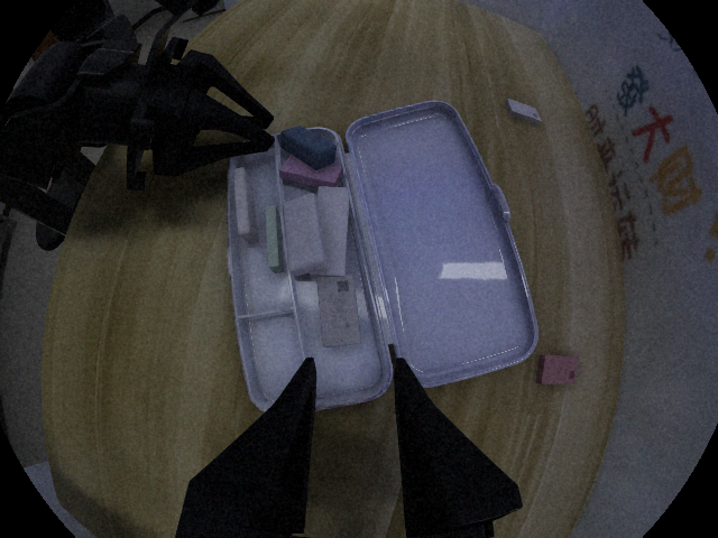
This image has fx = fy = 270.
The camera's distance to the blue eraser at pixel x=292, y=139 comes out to 17 centimetres.
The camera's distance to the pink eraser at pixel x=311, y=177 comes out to 18 centimetres.
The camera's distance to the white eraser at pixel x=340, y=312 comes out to 16 centimetres.
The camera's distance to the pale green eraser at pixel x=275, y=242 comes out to 16 centimetres.
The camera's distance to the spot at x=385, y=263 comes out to 18 centimetres.
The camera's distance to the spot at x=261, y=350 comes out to 16 centimetres.
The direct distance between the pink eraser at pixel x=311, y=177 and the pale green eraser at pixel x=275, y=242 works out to 5 centimetres.
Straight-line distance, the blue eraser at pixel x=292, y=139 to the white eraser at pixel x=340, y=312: 13 centimetres.
